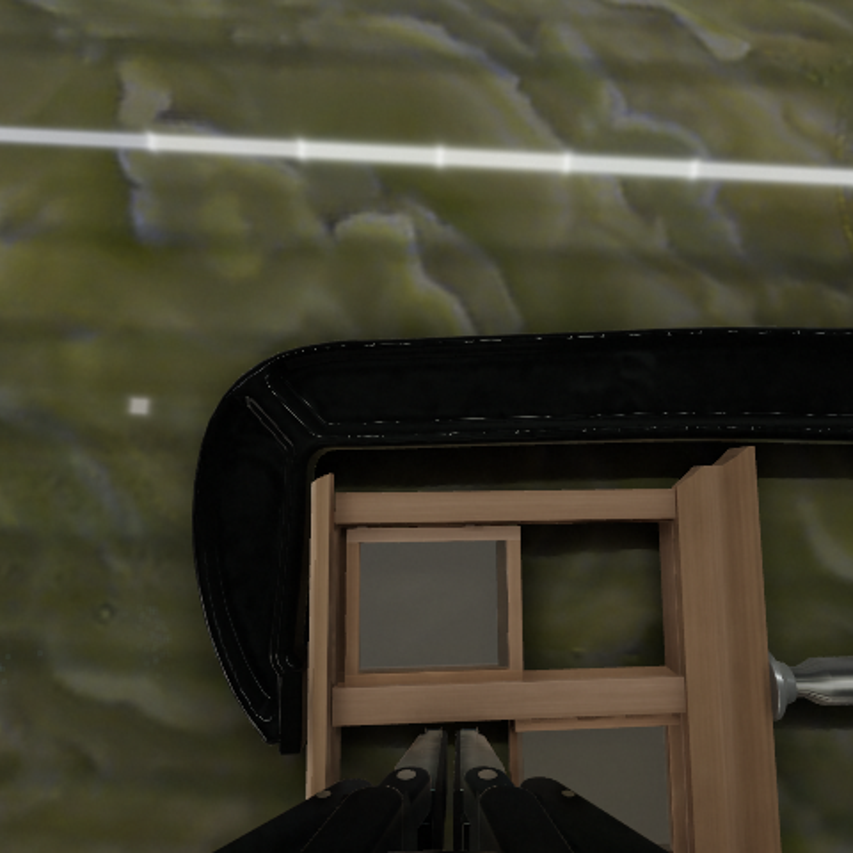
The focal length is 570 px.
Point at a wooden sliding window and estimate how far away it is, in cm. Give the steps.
Position in the image: (418, 656)
Opposite edges: (309, 678), (767, 649)
Size in the image = √((767 − 309)² + (678 − 649)²) = 459 px
Real size ≈ 14.5 cm
Distance = focal length × real size / size in the image = 570 × 14.5 / 459 = 18.0 cm
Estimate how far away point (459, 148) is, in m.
0.23
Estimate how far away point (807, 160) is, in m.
0.23
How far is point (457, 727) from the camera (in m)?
0.20
